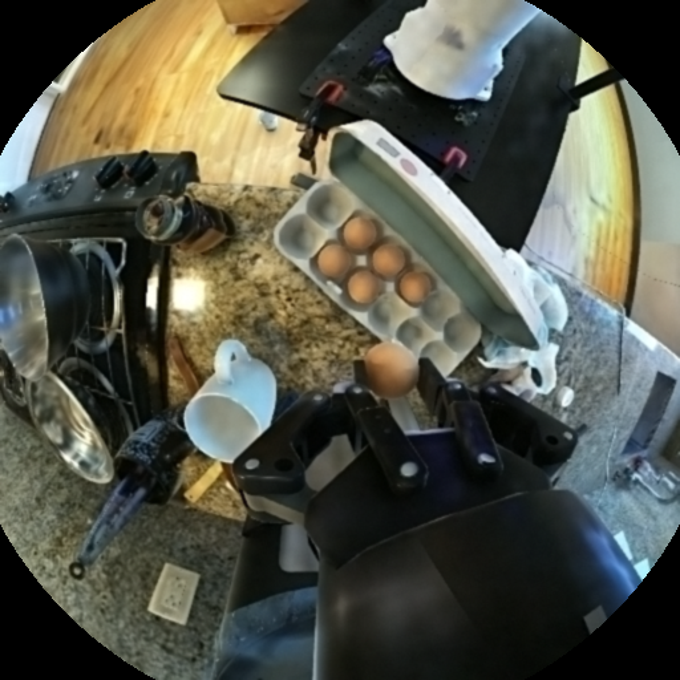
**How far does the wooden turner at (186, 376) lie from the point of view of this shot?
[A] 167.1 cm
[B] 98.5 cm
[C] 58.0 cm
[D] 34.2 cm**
D

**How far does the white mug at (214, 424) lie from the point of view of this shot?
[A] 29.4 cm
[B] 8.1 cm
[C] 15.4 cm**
A

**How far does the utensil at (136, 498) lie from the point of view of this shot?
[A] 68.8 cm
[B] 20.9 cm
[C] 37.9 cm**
B

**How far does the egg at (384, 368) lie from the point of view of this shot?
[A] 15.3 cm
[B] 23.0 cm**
A

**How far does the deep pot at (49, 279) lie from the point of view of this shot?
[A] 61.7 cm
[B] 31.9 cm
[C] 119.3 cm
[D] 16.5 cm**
D

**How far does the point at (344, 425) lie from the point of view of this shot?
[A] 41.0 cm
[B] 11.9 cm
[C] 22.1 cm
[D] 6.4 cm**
B

